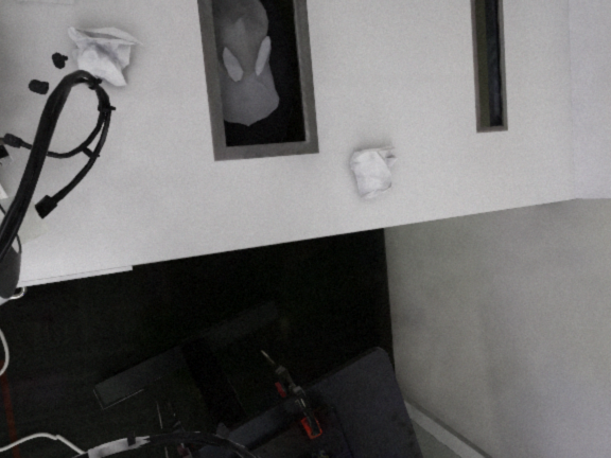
(1) Depth of the crumpled white paper @ 98,48 from the viewer in millimeters? Use a full sentence.
Solution: The z-distance from the camera to the crumpled white paper @ 98,48 is 552 mm.
(2) Guess how far the spot at 329,385 is from the lens. Give it in millimeters. Use a full sentence.
Solution: From the viewpoint of this photo, the spot at 329,385 is 840 mm away.
(3) Measure the straight-line distance from the crumpled white paper @ 98,48 to the spot at 329,385. Give it in millimeters. Use a full sentence.
Solution: The real-world distance between the crumpled white paper @ 98,48 and the spot at 329,385 is approximately 658 mm.
(4) Camera distance of the spot at 99,383 in millimeters? Use a full sentence.
Solution: The z-distance from the camera to the spot at 99,383 is 1340 mm.
(5) distance from camera to the spot at 167,326 in millimeters? Use a full sentence.
Solution: The depth of the spot at 167,326 is 1487 mm.
(6) Camera distance of the spot at 223,284 in millimeters? Use a full sentence.
Solution: The spot at 223,284 lies at roughly 1552 mm from the camera.
(7) Identify the one closer to the camera: the spot at 378,225 or the spot at 417,281. Use a full sentence.
Solution: Between the spot at 378,225 and the spot at 417,281, the one that comes first in depth is the spot at 378,225.
(8) Camera-to-spot at 607,238 range in millimeters? Use a full sentence.
Solution: Relative to the camera, the spot at 607,238 sits at a depth of 912 mm.
